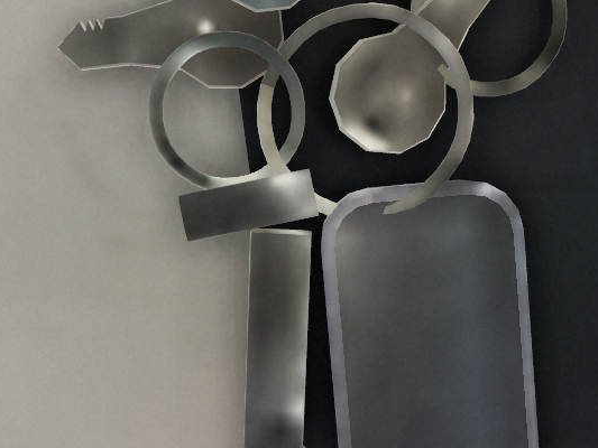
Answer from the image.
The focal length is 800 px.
### Compute the depth of the surface at (396, 3) in camera coordinates. Round it.
Estimated at 12cm.

### How far do you reckon the surface at (576, 171) is from the surface at (421, 286)? Round it.
roughly 3cm

### How far is the surface at (258, 234) from me, looking through this camera? Round it.
About 12cm.

### Under 29cm from the camera, the surface at (535, 113)? Write 1 for yes and 0 for no.
1

### Estimate the real-world distance between the surface at (258, 234) and the surface at (396, 3). Round it.
The distance is about 4cm.

